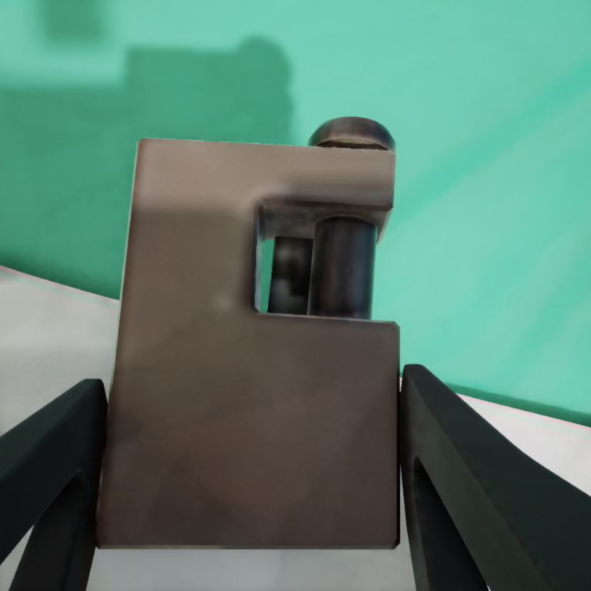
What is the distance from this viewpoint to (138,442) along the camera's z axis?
9.9 cm

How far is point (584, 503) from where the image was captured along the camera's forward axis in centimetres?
6.0

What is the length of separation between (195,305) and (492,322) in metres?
0.11

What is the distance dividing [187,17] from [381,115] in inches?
2.82

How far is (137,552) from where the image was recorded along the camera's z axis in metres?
0.16

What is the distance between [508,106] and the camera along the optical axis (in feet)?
0.66

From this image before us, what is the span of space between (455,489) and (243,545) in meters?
0.04

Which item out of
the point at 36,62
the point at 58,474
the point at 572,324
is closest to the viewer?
the point at 58,474

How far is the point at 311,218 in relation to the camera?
4.59 inches

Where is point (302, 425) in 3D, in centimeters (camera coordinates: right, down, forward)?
(0.1, 2.0, 10.0)

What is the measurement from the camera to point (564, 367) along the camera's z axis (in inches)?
6.99

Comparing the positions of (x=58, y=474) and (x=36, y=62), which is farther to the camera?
(x=36, y=62)

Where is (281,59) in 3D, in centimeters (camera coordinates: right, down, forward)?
(-0.5, -7.5, 20.5)

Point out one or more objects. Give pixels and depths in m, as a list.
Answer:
- brownish grey metal block [287,399]: 0.101 m

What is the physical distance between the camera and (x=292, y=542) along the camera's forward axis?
9.5 cm

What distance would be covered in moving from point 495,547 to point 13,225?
170 mm

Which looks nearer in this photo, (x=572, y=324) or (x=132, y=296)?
(x=132, y=296)

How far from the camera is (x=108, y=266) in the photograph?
0.19m
